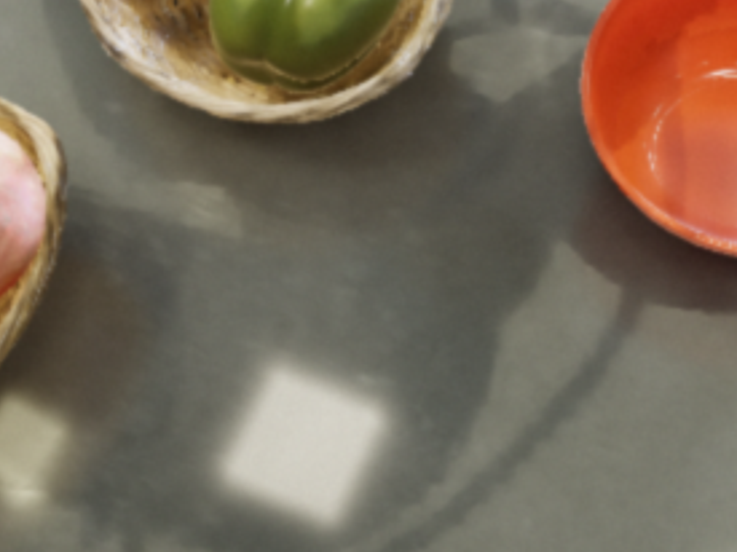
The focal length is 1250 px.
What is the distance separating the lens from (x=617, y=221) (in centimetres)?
51.3

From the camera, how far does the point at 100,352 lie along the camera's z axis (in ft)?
1.664

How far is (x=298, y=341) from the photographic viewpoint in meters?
0.501

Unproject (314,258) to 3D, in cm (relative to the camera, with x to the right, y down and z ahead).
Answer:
(-2.3, -0.7, 51.9)

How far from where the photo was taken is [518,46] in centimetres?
56.4

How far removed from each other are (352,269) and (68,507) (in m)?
0.147

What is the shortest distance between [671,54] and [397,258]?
14.3 cm

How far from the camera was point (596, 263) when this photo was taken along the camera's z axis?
50.4 centimetres

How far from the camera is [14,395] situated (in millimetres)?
501

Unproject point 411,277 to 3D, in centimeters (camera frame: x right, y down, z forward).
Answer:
(1.7, 0.0, 51.0)

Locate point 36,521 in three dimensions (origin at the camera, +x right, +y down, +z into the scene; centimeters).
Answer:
(-12.7, 9.3, 47.3)

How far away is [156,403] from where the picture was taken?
0.493 meters

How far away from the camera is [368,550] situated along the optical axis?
1.494 feet

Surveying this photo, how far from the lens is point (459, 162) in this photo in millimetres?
536
